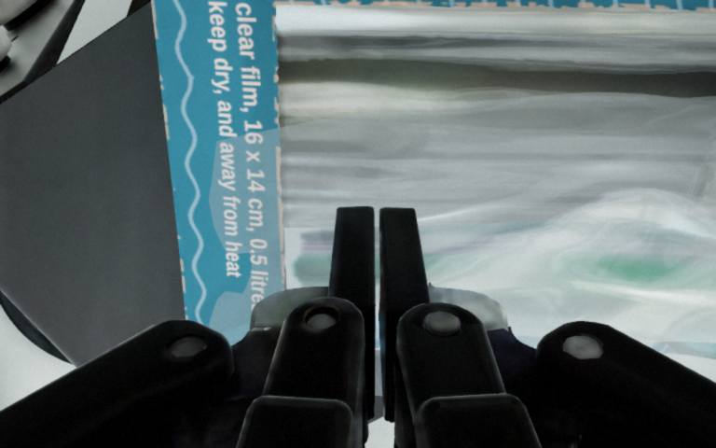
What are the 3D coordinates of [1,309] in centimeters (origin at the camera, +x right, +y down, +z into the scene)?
(-24.7, 5.9, 58.8)

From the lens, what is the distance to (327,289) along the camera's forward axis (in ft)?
0.448

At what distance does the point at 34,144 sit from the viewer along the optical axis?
12.33 inches

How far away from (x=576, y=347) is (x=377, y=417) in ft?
0.882

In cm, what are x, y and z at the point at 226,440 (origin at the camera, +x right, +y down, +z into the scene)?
(-1.8, 3.0, 11.9)

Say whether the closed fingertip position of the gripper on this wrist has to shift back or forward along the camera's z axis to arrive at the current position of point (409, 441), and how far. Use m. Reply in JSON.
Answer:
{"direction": "back", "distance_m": 0.042}

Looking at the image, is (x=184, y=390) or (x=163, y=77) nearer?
(x=184, y=390)

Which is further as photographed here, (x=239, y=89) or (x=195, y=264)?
(x=195, y=264)

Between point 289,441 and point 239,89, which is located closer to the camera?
point 289,441

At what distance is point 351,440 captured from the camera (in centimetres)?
9.6

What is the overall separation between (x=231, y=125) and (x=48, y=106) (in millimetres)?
113

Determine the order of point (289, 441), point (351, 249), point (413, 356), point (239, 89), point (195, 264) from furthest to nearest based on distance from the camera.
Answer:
point (195, 264) > point (239, 89) > point (351, 249) > point (413, 356) > point (289, 441)

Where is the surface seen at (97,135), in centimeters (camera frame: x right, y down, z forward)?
(-9.6, -3.2, 31.2)

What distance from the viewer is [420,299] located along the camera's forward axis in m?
0.129

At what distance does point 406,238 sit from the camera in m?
0.146

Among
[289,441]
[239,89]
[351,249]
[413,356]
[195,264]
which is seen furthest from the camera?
[195,264]

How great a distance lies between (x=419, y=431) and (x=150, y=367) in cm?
3.5

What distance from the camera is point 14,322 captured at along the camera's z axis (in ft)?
1.871

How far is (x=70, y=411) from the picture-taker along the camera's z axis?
0.330ft

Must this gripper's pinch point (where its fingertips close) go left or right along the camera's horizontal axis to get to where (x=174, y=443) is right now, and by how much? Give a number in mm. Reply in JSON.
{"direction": "left", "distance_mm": 29}

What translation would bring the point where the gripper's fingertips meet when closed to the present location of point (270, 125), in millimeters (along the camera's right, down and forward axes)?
(-26, -31, 62)

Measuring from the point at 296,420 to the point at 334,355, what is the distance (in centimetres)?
1.8

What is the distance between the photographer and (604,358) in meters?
0.110

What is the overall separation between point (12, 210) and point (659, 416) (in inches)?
11.11

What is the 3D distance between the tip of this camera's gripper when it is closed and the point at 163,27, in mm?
94

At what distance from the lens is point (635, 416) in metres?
0.104
